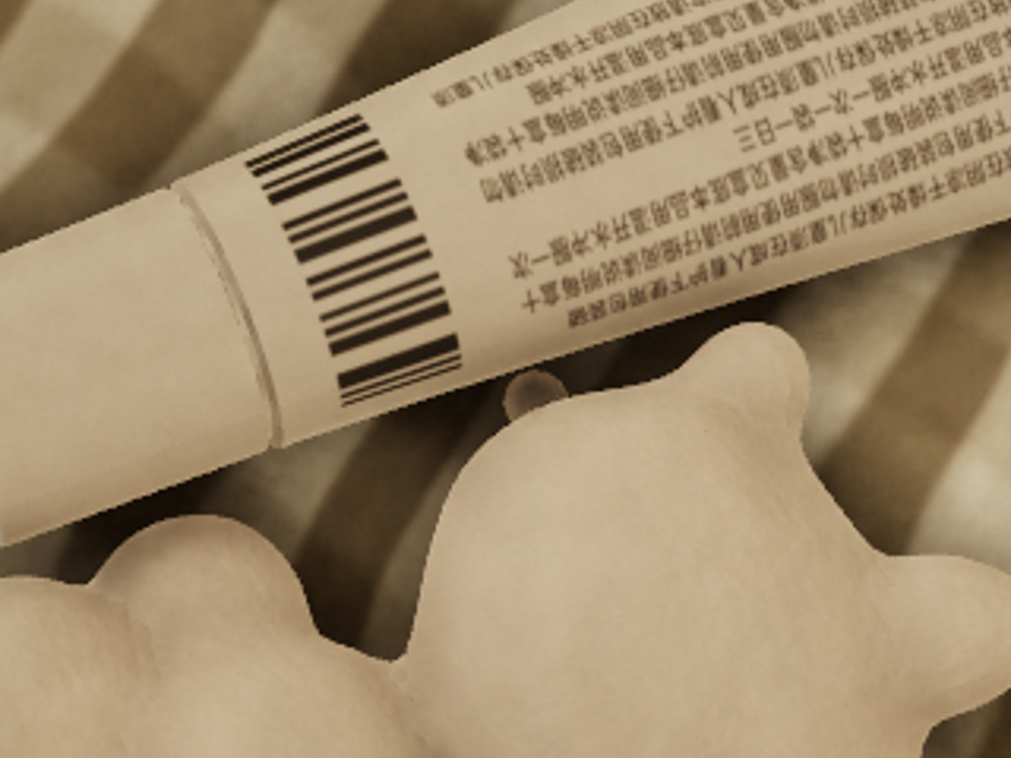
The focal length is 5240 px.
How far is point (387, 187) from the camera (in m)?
0.37
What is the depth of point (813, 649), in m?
0.35
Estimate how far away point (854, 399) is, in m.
0.38
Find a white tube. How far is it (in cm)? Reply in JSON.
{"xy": [873, 99], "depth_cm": 37.2}
